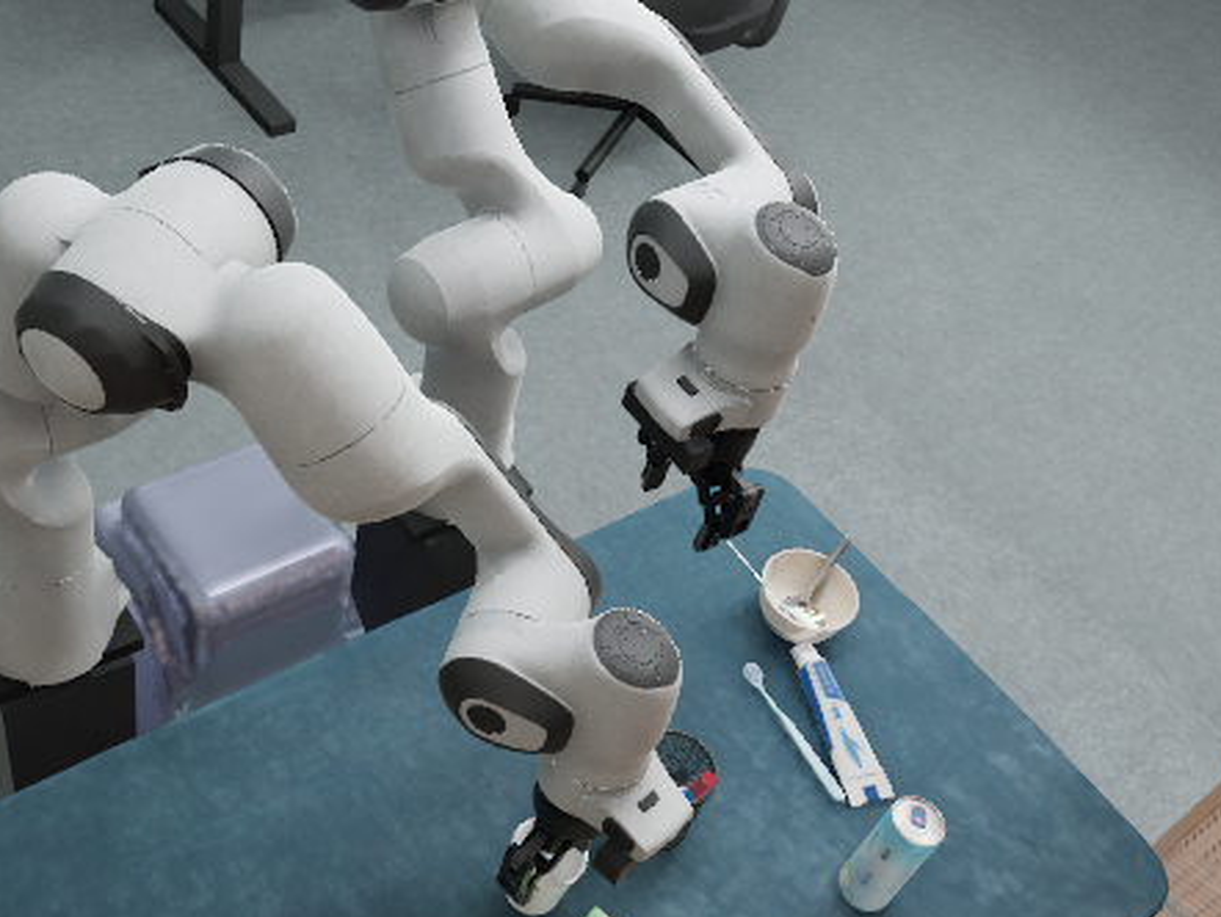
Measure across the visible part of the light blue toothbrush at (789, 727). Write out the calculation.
Actual span ≈ 18.4 cm
Opposite edges: (746, 664), (840, 803)
Span in pixels = √((840 - 746)² + (803 - 664)²) = 168 px
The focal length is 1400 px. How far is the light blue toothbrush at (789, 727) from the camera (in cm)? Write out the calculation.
Depth = focal length · actual span / span in pixels = 1400 · 18.4 / 168 = 153.3 cm
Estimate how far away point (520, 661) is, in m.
1.040
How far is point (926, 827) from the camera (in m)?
1.341
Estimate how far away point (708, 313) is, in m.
1.131
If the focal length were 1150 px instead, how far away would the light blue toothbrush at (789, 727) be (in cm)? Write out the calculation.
Depth = focal length · actual span / span in pixels = 1150 · 18.4 / 168 = 126.0 cm
